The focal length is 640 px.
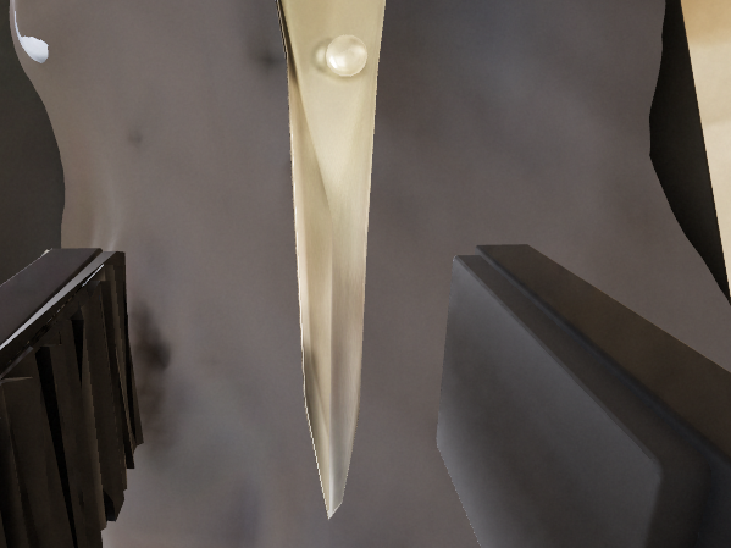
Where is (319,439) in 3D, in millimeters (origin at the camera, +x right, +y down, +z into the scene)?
(-10, 35, 133)

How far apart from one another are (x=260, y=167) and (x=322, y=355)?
0.461ft

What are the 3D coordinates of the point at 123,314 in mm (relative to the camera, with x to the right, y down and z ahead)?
(-30, 5, 74)

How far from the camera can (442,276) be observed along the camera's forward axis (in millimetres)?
240

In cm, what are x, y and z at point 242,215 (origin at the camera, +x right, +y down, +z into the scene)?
(-5.2, -2.4, 26.0)

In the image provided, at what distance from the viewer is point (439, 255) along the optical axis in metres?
0.242

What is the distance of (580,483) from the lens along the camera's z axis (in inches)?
1.89

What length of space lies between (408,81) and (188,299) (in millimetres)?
125

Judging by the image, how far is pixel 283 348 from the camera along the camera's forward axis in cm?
25.3

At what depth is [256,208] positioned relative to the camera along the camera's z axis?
0.848ft

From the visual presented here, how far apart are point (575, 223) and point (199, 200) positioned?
0.475 feet

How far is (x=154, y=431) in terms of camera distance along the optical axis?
254 millimetres

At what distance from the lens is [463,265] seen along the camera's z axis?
7.7 centimetres

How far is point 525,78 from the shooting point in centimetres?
24.8

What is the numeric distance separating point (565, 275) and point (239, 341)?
8.14 inches

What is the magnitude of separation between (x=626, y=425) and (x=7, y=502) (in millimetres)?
41

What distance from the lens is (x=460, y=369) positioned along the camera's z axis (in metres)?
0.078
